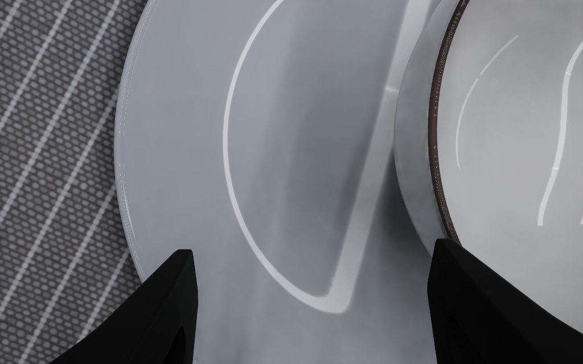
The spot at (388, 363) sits nine centimetres from the gripper's fingertips.
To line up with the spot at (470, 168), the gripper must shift right.
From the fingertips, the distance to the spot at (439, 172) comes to three centimetres.
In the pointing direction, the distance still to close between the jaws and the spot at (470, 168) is seven centimetres.
